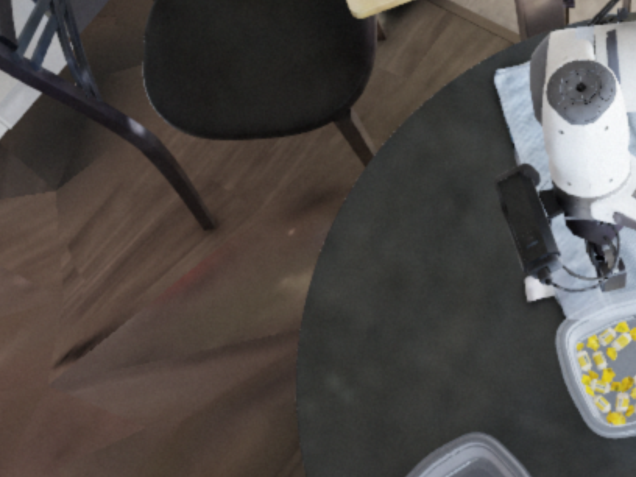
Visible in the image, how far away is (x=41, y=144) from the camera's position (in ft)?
8.582

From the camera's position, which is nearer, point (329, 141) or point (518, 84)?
point (518, 84)

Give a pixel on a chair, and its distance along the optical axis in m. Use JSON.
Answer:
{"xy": [253, 49], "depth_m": 1.978}

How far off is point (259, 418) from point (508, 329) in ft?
3.132

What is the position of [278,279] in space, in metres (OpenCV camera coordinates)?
(-0.088, 0.093, 2.318)

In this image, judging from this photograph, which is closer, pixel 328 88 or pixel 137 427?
pixel 328 88

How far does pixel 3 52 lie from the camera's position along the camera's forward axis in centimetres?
164.8

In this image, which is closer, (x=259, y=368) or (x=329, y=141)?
(x=259, y=368)

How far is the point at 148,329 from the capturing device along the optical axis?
7.738 feet

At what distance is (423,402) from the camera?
1.380m

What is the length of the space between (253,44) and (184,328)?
0.702 meters

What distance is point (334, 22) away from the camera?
6.418 feet

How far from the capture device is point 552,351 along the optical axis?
4.453 ft

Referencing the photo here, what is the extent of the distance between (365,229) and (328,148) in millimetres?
937

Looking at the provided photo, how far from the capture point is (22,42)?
1.690 m

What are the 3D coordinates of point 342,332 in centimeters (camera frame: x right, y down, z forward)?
(3.5, 13.3, 144.3)

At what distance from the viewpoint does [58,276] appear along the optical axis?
97.17 inches

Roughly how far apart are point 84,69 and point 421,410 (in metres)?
0.907
